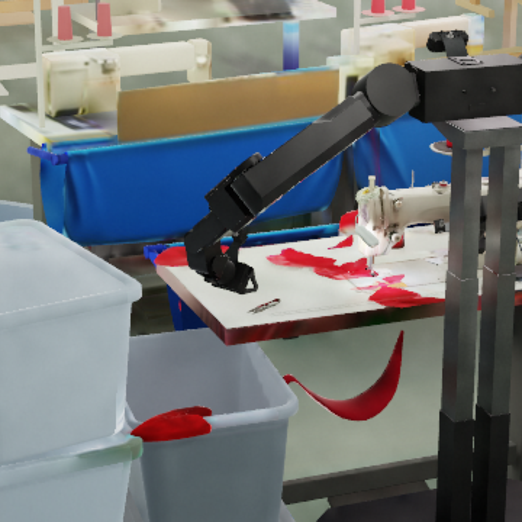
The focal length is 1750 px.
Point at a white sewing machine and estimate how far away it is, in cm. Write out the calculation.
Position in the image: (383, 212)
Edge pixels: (358, 246), (444, 180)
Apparent size = √((444 − 358)² + (246 − 180)²) = 108 px
Actual size ≈ 26.9 cm
Depth = focal length × actual size ÷ apparent size = 1750 × 26.9 ÷ 108 = 435.9 cm
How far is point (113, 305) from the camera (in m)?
3.61
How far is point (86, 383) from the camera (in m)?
3.66
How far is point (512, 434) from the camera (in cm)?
492.6
